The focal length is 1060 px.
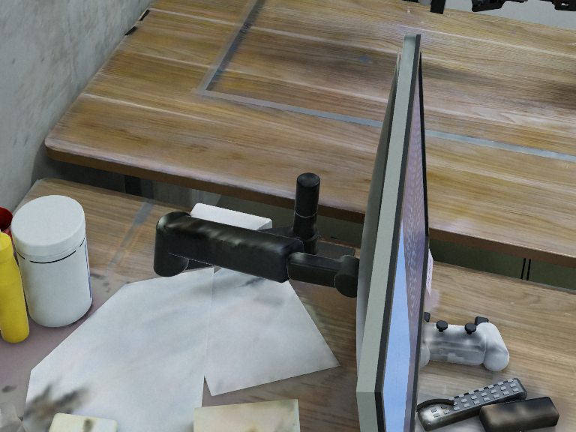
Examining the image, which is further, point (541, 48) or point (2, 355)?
point (541, 48)

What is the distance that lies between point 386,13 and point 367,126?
42.6cm

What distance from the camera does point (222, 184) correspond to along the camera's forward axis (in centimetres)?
186.3

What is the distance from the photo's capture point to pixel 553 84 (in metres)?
2.125

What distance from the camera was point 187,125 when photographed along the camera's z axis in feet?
6.531

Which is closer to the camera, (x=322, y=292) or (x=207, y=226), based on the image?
(x=207, y=226)

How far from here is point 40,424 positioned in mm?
1524

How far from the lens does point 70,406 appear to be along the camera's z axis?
5.084 feet

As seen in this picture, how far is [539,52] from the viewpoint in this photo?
7.263ft

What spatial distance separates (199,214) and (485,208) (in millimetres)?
492

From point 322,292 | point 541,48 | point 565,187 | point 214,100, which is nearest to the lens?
point 322,292

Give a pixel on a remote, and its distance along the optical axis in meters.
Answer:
(438,412), 1.534 meters

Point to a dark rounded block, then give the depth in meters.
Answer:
[511, 412], 1.527 meters

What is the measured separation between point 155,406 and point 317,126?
26.73 inches

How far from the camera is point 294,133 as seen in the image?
1981 mm

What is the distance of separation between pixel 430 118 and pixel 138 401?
81.9 centimetres

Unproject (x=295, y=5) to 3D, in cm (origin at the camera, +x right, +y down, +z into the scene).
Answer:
(1.6, -46.2, 233.7)

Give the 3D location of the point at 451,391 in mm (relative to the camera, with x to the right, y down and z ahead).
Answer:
(245, 263, 1591)

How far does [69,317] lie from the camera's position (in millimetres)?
1662
